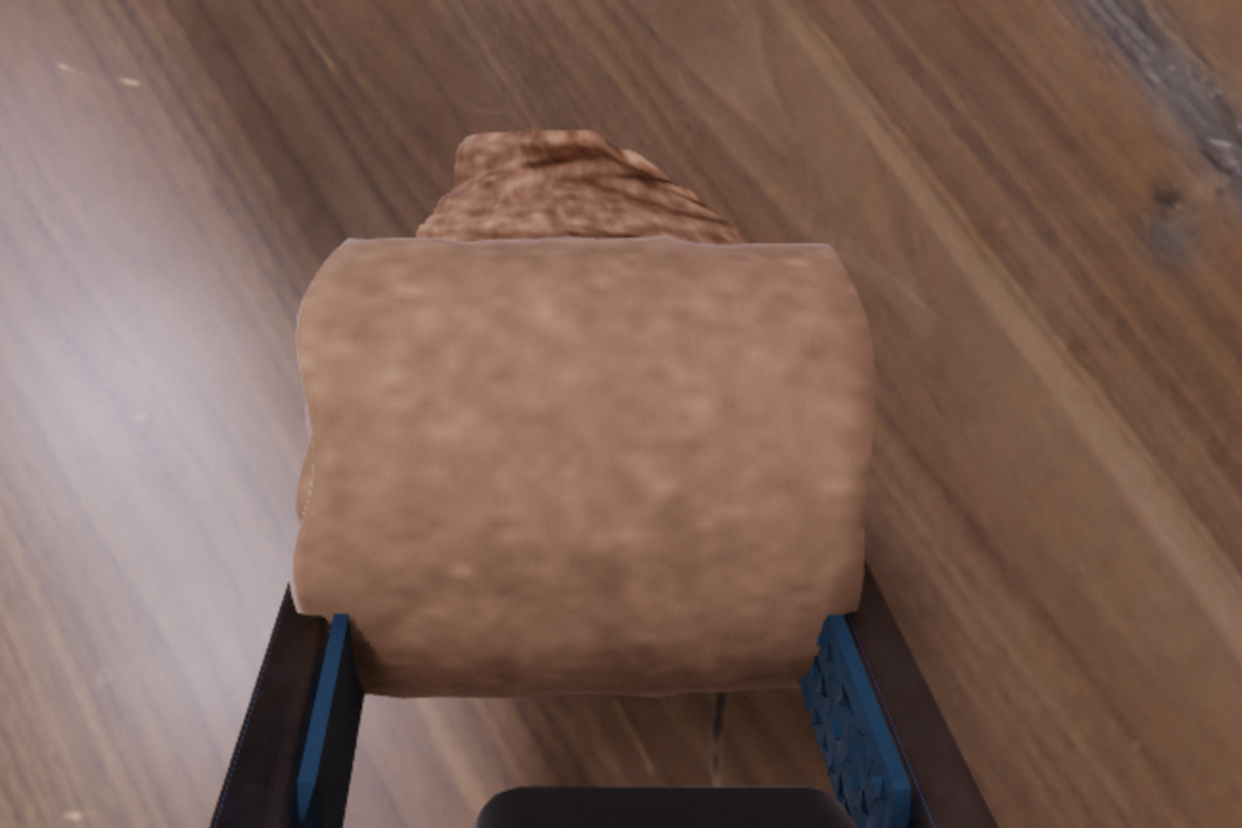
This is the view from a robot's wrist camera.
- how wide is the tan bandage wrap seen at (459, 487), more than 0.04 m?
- Yes.
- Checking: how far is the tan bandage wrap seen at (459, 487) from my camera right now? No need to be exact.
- About 0.14 m.
